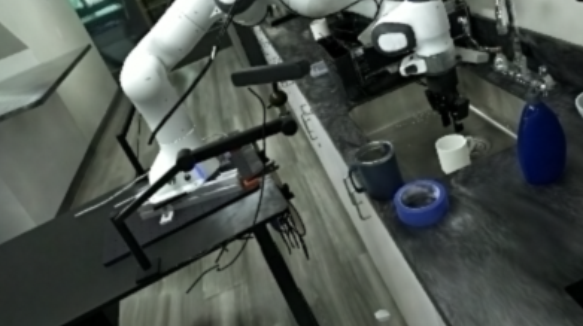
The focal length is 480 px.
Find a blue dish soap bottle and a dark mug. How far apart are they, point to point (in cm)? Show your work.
Blue dish soap bottle: pixel (550, 163), depth ≈ 91.8 cm
Dark mug: pixel (380, 168), depth ≈ 103.5 cm
Gap in the image plane ≈ 30.4 cm
Depth gap = 103.5 - 91.8 = 11.7 cm
Straight-line distance = √(gap in the image plane² + depth gap²) = √(30.4² + 11.7²) = 32.6 cm
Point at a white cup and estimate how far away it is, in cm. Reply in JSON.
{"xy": [457, 151], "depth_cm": 125.0}
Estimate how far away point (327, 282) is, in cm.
214.5
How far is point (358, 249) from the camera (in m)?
2.256
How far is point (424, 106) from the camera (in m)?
1.617
